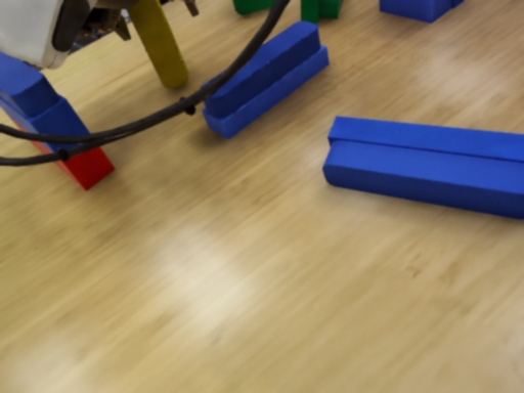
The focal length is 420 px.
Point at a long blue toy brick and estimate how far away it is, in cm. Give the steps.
Pixel: (408, 150)
Endpoints: (421, 202), (431, 125)
Size in pixels = sqrt((431 - 421)^2 + (202 - 125)^2) = 78 px
True size ≈ 4.9 cm
Depth = focal length * true size / size in pixels = 420 * 4.9 / 78 = 26.4 cm
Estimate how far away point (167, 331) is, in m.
0.248
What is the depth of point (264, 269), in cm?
26.0
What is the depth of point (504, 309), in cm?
21.0
